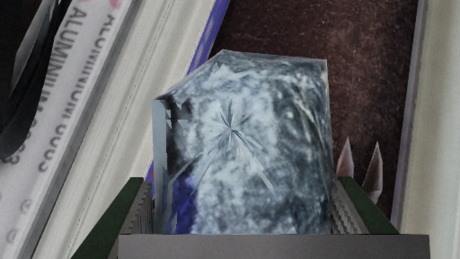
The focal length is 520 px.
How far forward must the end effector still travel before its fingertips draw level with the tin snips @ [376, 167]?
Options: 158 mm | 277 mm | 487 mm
158 mm
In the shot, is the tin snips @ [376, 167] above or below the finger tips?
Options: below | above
above
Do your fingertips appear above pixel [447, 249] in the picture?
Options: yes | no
yes
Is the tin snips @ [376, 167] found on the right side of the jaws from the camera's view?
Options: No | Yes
Yes
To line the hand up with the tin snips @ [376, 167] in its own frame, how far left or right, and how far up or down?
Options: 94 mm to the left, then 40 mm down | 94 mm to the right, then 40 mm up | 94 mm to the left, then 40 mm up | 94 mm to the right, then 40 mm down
94 mm to the right, then 40 mm down
